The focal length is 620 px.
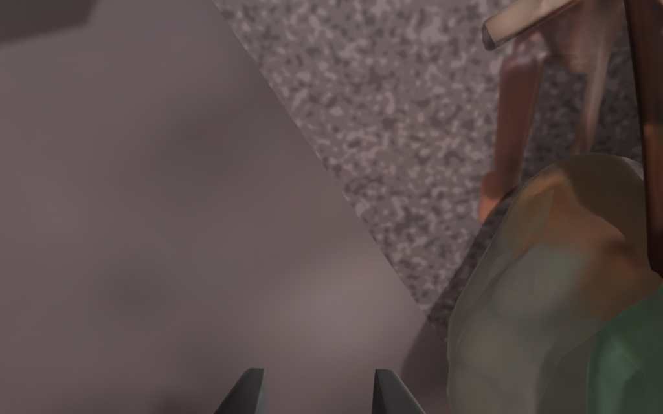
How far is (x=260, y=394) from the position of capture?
97 mm

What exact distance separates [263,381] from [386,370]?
0.020m

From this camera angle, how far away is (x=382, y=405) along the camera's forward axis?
0.094 m

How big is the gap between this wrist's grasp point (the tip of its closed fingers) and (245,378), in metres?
0.016

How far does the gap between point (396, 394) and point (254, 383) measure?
0.073 ft

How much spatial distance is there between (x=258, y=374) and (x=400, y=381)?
0.023m

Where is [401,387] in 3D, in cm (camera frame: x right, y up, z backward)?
(1.1, -2.8, -9.7)

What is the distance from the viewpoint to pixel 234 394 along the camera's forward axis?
3.69 inches

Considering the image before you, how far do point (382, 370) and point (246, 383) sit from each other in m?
0.023

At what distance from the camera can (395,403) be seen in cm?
9.2

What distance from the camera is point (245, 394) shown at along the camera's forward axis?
0.094 metres

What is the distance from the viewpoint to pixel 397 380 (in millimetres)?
100

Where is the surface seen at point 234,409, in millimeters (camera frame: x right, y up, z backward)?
(-14, -29, -89)

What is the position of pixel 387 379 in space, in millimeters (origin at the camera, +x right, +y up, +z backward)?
(9, -28, -100)

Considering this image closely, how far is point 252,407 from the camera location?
3.53 inches

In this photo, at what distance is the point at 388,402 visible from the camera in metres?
0.092

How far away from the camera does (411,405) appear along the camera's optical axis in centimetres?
9.1

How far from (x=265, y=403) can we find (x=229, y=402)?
0.018 meters

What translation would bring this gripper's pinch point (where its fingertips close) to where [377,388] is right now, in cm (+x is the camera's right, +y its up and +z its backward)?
(1.0, 0.3, 0.7)
